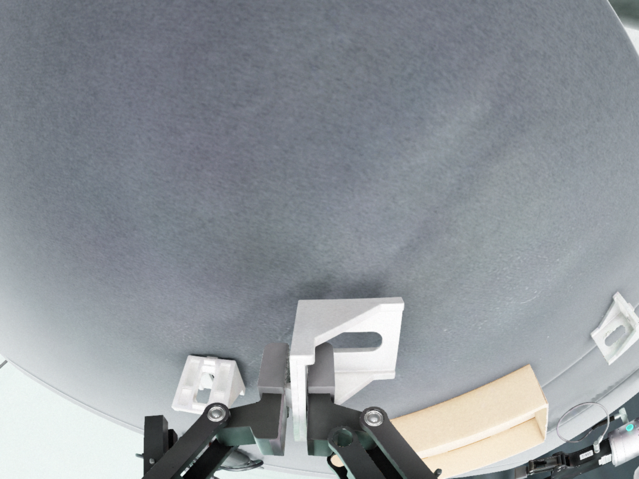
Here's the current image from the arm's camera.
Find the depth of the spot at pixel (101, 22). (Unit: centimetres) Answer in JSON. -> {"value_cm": 7.3}
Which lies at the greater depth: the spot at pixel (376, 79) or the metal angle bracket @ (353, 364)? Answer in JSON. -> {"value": "metal angle bracket @ (353, 364)"}
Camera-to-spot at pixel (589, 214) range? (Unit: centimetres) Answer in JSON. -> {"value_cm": 12.0}
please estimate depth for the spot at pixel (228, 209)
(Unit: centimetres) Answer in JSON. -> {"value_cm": 12.1}
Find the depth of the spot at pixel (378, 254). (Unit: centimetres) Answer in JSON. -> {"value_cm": 13.4}
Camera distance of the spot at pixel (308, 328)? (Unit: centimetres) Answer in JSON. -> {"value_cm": 9.1}
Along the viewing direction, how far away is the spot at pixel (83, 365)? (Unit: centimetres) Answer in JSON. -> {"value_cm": 21.5}
